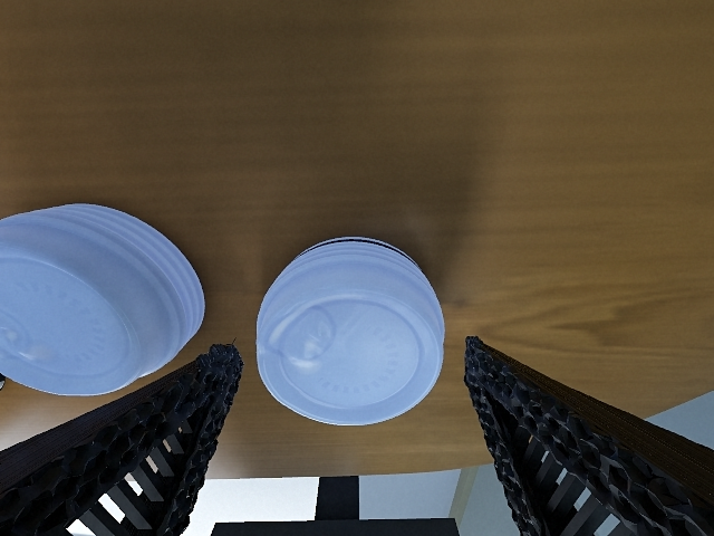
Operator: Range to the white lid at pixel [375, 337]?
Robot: 8.8 cm.
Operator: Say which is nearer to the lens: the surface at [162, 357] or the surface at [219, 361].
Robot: The surface at [219, 361].
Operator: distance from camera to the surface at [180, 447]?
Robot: 7.0 cm.
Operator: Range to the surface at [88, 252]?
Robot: 8.3 cm.
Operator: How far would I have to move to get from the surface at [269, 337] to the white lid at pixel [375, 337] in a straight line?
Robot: 3.8 cm.
